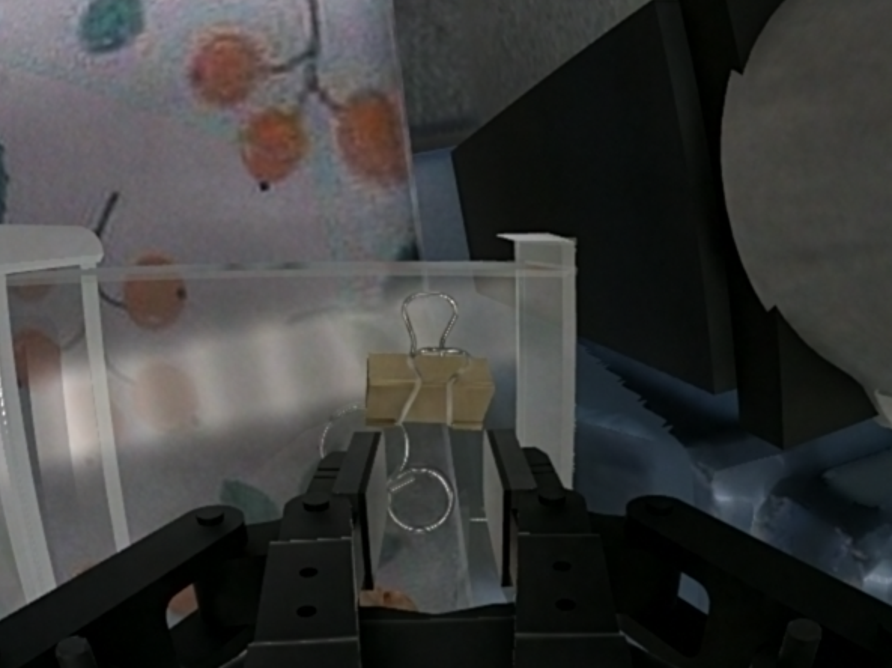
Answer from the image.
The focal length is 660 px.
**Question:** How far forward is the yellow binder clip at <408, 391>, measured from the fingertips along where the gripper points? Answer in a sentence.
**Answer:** The gripper's remaining advance to be level with the yellow binder clip at <408, 391> is 25mm.

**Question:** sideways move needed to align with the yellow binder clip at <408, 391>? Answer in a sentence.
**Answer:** Relative to the jaws, the side-to-side position of the yellow binder clip at <408, 391> is 7mm to the left.

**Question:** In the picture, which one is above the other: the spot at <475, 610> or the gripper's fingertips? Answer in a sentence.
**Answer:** The gripper's fingertips appear above the spot at <475, 610> in the picture.

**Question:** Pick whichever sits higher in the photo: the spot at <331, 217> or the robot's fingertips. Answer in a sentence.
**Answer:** The spot at <331, 217> is higher in the photo.

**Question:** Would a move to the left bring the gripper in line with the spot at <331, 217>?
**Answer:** Yes.

